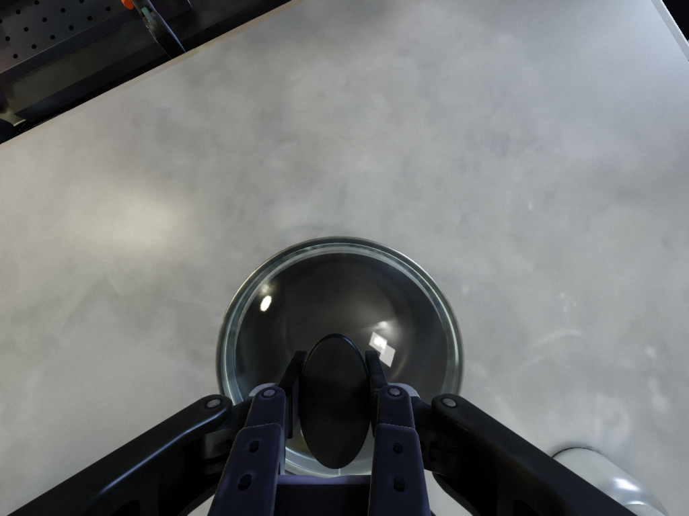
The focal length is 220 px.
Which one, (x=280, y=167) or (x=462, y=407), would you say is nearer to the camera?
(x=462, y=407)

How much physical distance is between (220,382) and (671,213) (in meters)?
0.47

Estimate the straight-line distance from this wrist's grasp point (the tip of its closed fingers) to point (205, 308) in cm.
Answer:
19.2

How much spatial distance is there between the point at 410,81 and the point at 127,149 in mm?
338

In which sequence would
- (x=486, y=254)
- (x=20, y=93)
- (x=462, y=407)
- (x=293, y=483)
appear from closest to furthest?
(x=293, y=483)
(x=462, y=407)
(x=486, y=254)
(x=20, y=93)

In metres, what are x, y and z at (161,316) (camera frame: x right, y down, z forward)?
(-0.206, 0.066, 0.249)

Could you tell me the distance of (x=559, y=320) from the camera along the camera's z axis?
23.8cm

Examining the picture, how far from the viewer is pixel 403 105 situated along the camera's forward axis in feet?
0.83

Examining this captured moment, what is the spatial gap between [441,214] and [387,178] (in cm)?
7.3

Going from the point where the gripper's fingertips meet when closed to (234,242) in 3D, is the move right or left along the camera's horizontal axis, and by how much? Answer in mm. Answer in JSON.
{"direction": "left", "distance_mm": 120}

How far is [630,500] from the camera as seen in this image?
0.611 ft

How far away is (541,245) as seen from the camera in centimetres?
24.2

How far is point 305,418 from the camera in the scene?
104mm

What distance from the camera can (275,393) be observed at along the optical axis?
85 millimetres

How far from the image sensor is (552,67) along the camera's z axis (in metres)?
0.25

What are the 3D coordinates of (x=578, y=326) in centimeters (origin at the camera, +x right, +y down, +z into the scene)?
(25.2, 7.3, 23.8)

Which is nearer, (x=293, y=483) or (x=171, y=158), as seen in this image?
(x=293, y=483)

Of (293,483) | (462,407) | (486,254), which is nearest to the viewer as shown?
(293,483)

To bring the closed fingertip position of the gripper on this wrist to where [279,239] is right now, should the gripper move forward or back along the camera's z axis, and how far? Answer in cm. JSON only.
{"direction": "forward", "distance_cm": 12.0}

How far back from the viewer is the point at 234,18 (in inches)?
11.54

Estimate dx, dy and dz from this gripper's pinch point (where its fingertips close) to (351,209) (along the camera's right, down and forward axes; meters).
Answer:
(0.013, -0.119, 0.119)

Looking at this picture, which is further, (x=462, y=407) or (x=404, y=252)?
(x=404, y=252)

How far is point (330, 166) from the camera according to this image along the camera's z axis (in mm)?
252

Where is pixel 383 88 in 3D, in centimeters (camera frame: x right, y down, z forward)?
(4.4, -19.5, 25.5)

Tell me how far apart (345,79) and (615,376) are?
1.439ft

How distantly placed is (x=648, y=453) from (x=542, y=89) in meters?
0.41

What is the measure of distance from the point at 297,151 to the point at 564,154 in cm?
29.9
